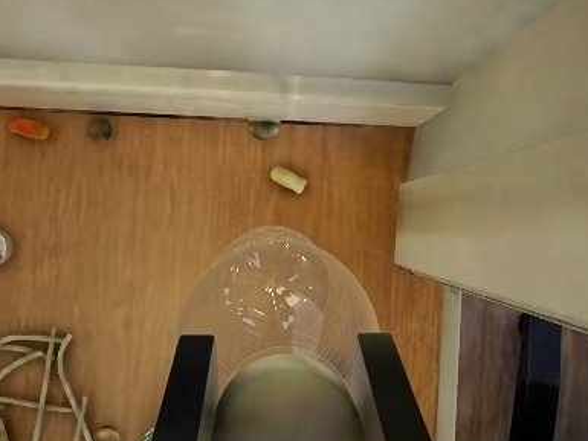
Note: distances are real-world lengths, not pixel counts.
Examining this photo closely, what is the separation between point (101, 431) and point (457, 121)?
1.017 ft

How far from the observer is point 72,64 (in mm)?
272

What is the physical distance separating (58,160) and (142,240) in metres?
0.082

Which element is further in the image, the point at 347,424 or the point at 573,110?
the point at 573,110

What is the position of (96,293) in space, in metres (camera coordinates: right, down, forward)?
(-0.141, 0.052, 0.331)

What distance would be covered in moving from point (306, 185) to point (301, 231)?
0.033 metres

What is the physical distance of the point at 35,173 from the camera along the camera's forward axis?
1.076 ft

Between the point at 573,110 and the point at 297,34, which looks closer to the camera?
the point at 573,110

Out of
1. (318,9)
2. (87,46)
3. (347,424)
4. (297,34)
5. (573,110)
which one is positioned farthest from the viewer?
(87,46)

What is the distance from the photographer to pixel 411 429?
2.98 inches

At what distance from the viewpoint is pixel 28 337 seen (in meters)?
0.316

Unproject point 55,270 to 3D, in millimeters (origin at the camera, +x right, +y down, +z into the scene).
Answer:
(-170, 36, 328)

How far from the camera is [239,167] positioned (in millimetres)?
339

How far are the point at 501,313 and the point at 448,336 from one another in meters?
0.842

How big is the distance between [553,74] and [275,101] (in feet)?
0.499

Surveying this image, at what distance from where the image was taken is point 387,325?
0.346 meters

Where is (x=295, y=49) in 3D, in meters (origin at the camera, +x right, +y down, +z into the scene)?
(0.000, -0.087, 0.242)

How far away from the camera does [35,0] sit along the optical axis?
195mm

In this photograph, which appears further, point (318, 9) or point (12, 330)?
point (12, 330)

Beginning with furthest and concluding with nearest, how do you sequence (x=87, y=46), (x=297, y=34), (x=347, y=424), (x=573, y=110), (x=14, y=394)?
(x=14, y=394) > (x=87, y=46) > (x=297, y=34) > (x=573, y=110) > (x=347, y=424)

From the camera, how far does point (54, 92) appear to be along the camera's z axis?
0.933ft

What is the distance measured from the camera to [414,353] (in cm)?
34.7

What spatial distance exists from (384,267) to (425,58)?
0.152 metres
